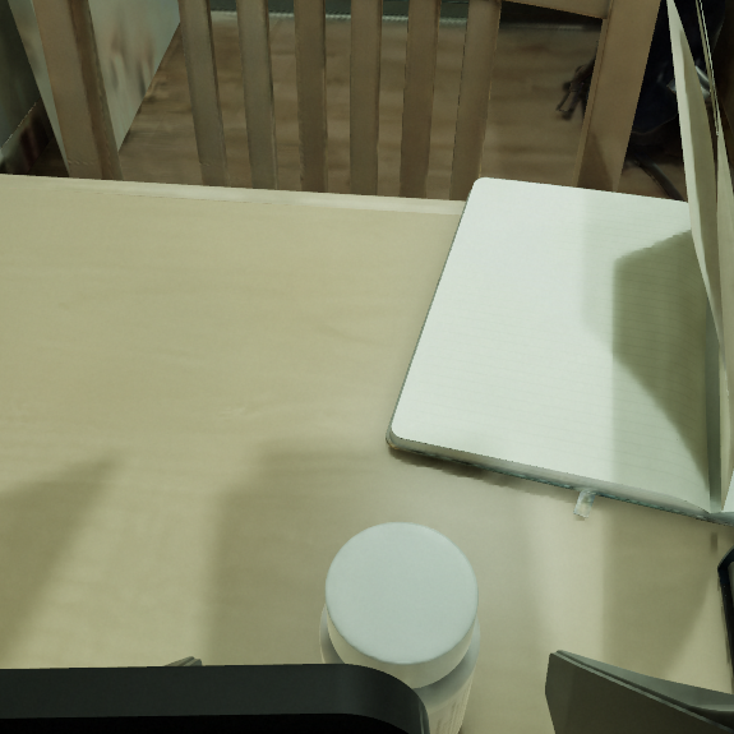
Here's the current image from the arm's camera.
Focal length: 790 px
Question: Distance from camera: which is greater, the open white notebook seen at (659, 389) or the spot at (197, 221)?
a. the open white notebook seen at (659, 389)
b. the spot at (197, 221)
Answer: b

Question: How far back from the lens is the spot at (497, 567)?
a. 0.329 m
b. 0.165 m
Answer: a

Question: Camera distance of the spot at (83, 725)?
a. 0.038 m
b. 0.026 m
c. 0.018 m
Answer: a

Question: How far away from the viewer does the spot at (195, 646) sit?
a. 0.671 m
b. 0.065 m
c. 0.307 m
d. 0.141 m
Answer: c

Question: depth of the spot at (635, 151)
a. 1.274 m
b. 1.866 m
Answer: b

Question: How far back from the lens is the spot at (656, 516)?
a. 0.995 m
b. 0.344 m
c. 0.585 m
Answer: b

Question: Depth estimate for the spot at (33, 447), please.
a. 0.771 m
b. 0.372 m
Answer: b

